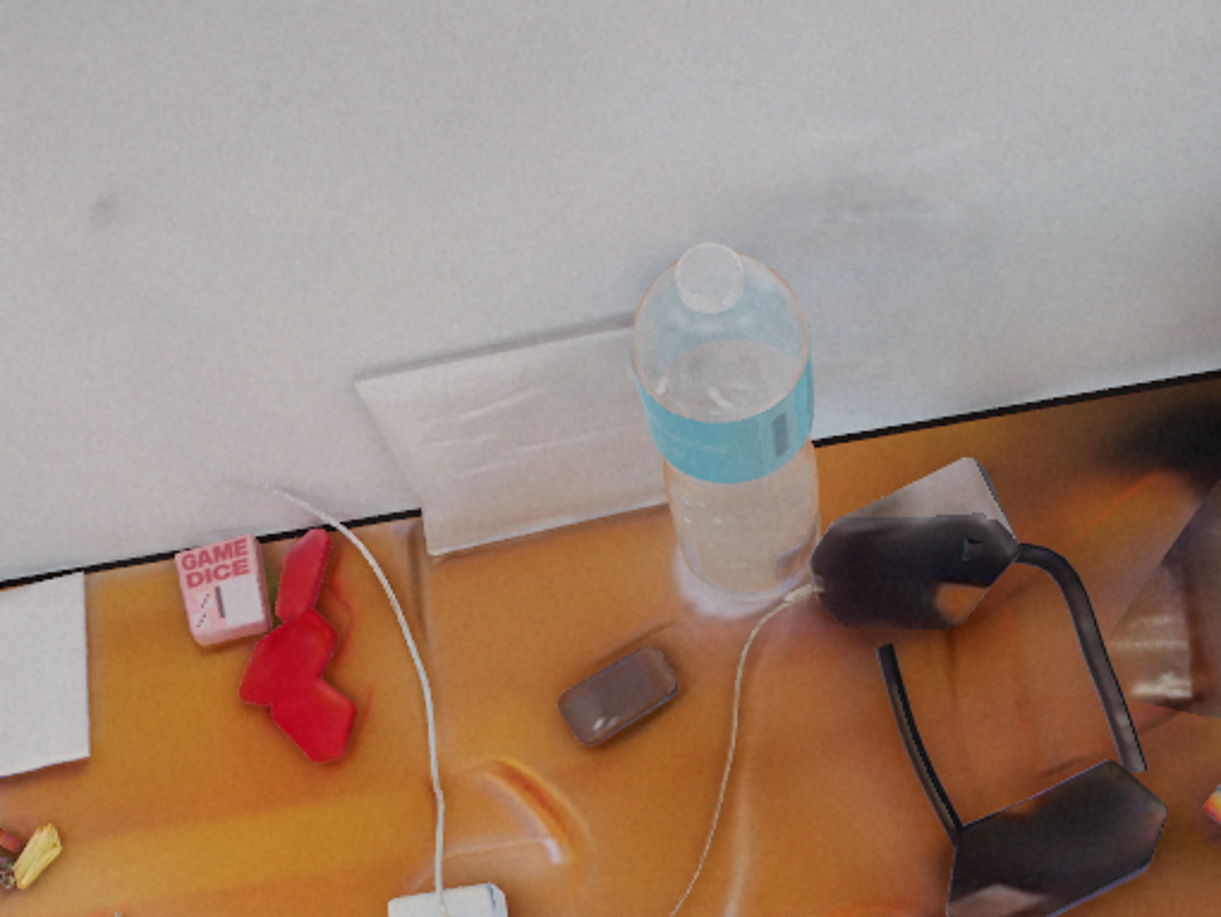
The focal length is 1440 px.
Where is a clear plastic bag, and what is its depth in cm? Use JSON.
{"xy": [1181, 647], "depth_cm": 91.7}
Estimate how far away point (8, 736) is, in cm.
94.4
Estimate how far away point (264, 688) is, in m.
0.937
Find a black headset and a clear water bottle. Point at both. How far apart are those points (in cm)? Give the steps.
Black headset: at (951, 537), depth ≈ 86.5 cm
Clear water bottle: at (743, 492), depth ≈ 80.6 cm
Gap in the image plane ≈ 12.6 cm
Depth gap = 86.5 − 80.6 = 5.9 cm
Total distance = √(gap in the image plane² + depth gap²) = √(12.6² + 5.9²) = 13.9 cm
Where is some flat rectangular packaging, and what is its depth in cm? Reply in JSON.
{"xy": [487, 448], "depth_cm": 91.2}
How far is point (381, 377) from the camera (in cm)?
84.4
